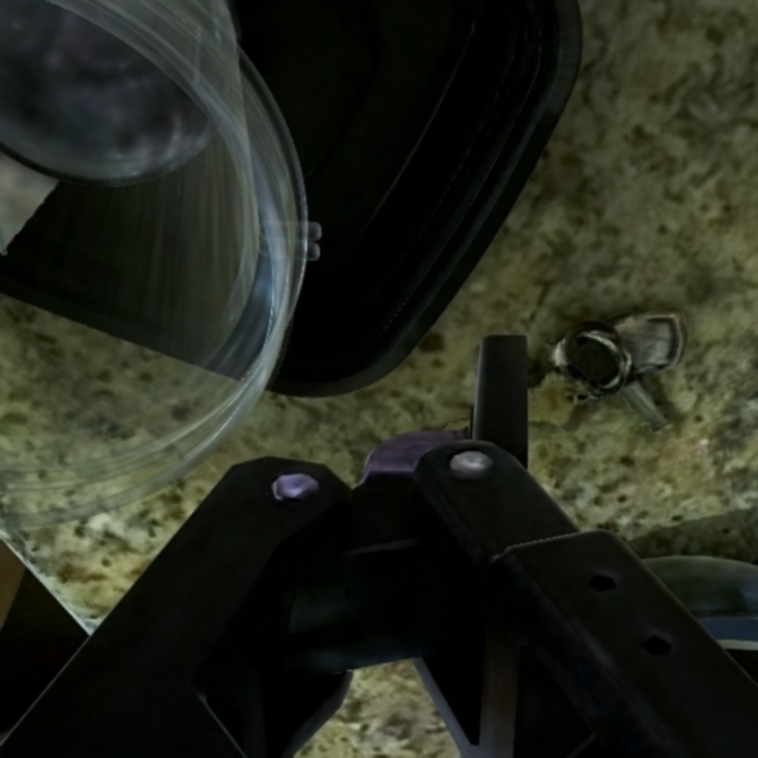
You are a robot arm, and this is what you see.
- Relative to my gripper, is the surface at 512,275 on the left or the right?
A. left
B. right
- A. left
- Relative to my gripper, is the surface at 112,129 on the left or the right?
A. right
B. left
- B. left
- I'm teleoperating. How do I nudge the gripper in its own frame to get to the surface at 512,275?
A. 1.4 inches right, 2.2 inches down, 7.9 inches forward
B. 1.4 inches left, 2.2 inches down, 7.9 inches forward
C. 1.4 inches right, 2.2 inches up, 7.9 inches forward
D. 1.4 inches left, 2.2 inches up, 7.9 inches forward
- B. 1.4 inches left, 2.2 inches down, 7.9 inches forward
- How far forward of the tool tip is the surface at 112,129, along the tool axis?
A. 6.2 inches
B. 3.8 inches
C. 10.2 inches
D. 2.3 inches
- A. 6.2 inches
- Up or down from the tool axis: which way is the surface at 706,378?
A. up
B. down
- B. down
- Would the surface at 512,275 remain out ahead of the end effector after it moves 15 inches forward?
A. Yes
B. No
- B. No
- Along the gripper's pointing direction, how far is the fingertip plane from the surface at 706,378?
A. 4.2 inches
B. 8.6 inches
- B. 8.6 inches
